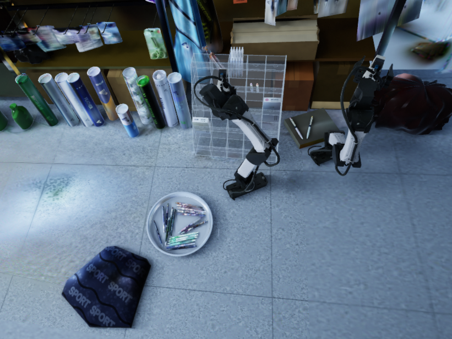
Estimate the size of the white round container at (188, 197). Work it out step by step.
True size ≈ 32.0 cm
Opposite edges: (146, 223), (213, 223)
Size in the image = 213 − 146 = 67 px
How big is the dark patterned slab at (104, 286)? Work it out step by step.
True size ≈ 33.6 cm
Opposite edges: (71, 276), (140, 298)
Size in the image = √((140 − 71)² + (298 − 276)²) = 72 px
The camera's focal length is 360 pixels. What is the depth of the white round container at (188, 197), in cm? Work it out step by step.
Depth = focal length × true size / size in the image = 360 × 32.0 / 67 = 171.9 cm
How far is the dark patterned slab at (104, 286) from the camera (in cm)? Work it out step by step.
Depth = focal length × true size / size in the image = 360 × 33.6 / 72 = 168.0 cm
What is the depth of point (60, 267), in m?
1.719
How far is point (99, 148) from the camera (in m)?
2.068
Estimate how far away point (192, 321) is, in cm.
150.8
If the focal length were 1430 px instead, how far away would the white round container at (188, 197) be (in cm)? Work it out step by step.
Depth = focal length × true size / size in the image = 1430 × 32.0 / 67 = 683.0 cm
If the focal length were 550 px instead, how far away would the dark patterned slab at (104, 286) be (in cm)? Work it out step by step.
Depth = focal length × true size / size in the image = 550 × 33.6 / 72 = 256.7 cm
